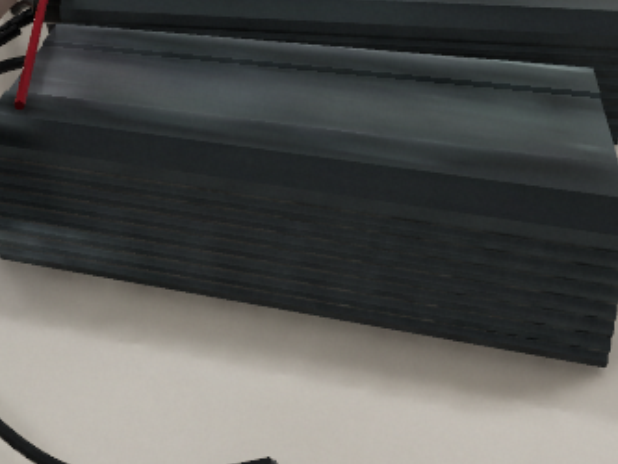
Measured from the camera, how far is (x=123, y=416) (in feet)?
1.225

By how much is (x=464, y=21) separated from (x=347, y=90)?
96 millimetres

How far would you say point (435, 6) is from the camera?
525 mm

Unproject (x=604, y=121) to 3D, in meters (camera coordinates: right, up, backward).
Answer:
(0.100, 0.038, -0.429)

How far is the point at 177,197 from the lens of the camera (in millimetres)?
412

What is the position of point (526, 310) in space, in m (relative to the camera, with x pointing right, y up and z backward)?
(0.069, -0.025, -0.399)

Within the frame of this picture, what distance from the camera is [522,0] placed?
52.7cm

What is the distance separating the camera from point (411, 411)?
381 mm

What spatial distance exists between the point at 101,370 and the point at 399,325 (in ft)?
0.332

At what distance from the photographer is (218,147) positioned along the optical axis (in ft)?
1.335

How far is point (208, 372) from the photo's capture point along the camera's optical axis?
1.294 feet

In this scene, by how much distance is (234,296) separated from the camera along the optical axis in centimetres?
42.7

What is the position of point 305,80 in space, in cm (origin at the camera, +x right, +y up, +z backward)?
(-0.2, 5.6, -45.6)

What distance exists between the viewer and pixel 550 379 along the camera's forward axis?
1.304 ft

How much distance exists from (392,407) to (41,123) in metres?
0.156

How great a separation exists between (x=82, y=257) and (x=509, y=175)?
0.505 feet
